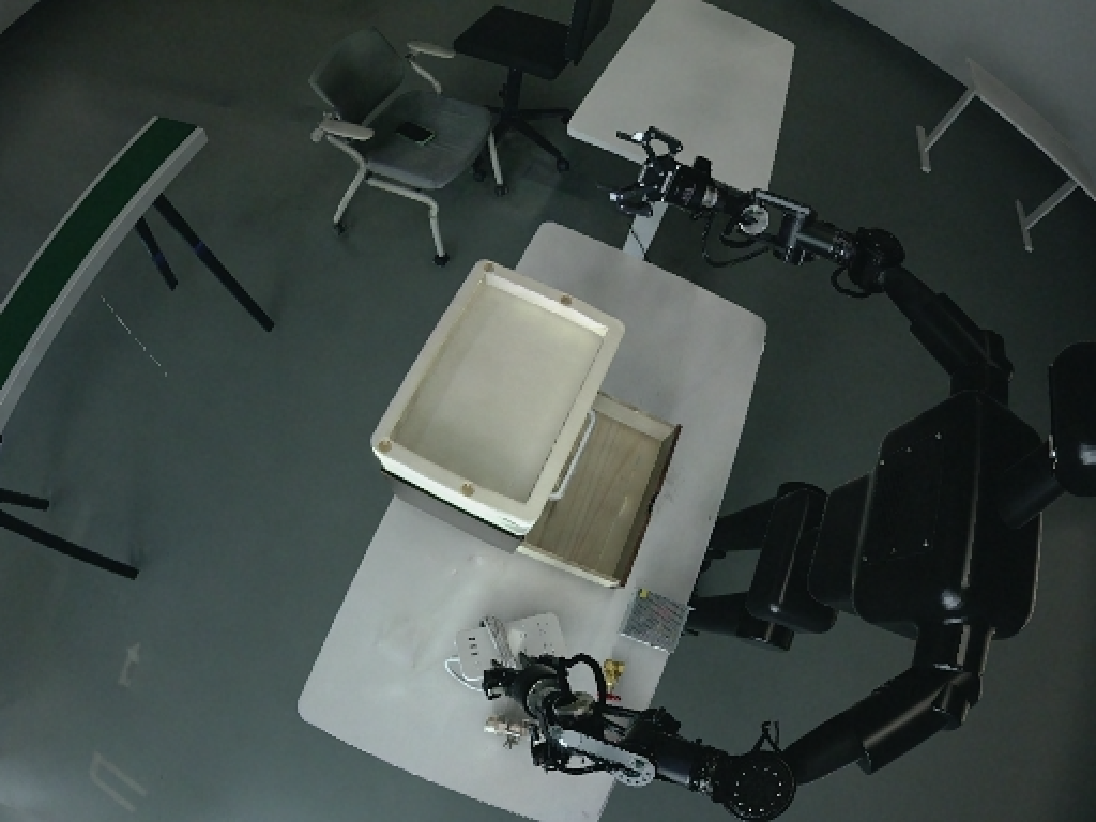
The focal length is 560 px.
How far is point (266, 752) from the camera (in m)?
1.379
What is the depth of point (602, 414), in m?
1.109
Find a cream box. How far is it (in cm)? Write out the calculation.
Position in the image: (497, 431)
Edges: (419, 353), (577, 432)
Apparent span = sqrt((577 - 419)^2 + (432 - 353)^2) = 177 px
Physical span: about 25.1 cm
Distance = focal length * physical span / apparent span = 560 * 25.1 / 177 = 79.4 cm
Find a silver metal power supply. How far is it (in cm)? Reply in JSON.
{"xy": [653, 619], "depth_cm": 95.3}
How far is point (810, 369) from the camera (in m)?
2.140
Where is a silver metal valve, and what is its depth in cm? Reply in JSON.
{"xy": [514, 728], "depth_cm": 85.9}
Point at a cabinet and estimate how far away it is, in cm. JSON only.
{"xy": [589, 525], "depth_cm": 102.7}
